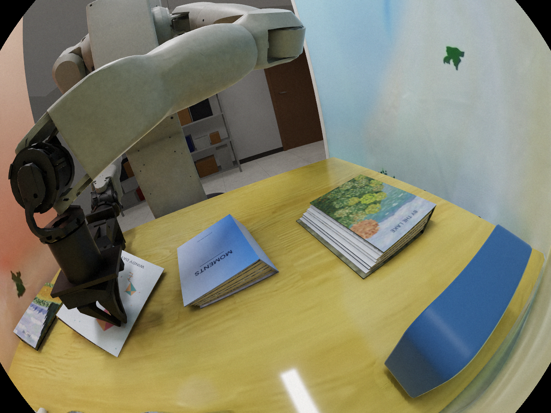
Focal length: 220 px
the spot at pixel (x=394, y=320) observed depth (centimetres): 18.2
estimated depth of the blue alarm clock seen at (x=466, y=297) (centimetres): 8.5
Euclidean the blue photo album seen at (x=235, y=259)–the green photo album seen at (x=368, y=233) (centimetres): 18.3
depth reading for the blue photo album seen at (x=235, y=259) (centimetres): 28.3
